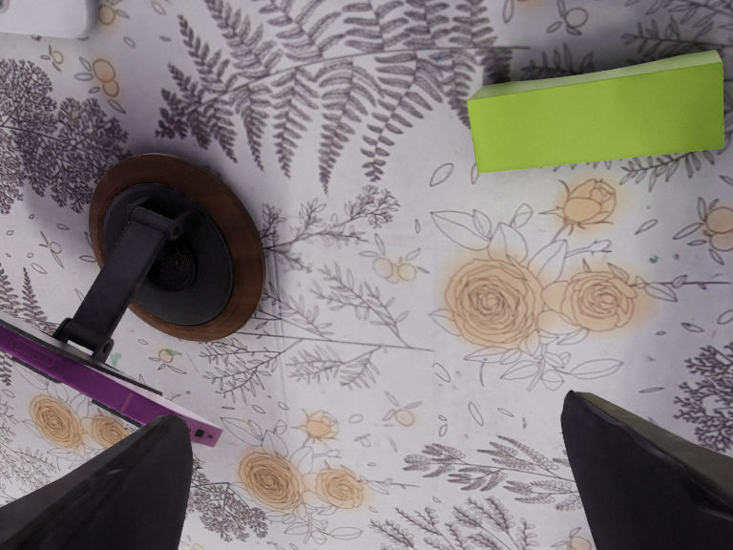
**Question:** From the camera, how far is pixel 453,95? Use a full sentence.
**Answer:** In this image, the depth of pixel 453,95 is roughly 255 millimeters.

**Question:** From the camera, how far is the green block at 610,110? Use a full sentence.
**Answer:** In this image, the depth of the green block at 610,110 is roughly 214 millimeters.

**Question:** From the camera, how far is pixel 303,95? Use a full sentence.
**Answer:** In this image, the depth of pixel 303,95 is roughly 276 millimeters.

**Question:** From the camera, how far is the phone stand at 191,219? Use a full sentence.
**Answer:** In this image, the depth of the phone stand at 191,219 is roughly 308 millimeters.

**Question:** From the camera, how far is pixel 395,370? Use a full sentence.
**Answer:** In this image, the depth of pixel 395,370 is roughly 317 millimeters.

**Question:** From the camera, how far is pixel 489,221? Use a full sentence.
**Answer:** In this image, the depth of pixel 489,221 is roughly 271 millimeters.

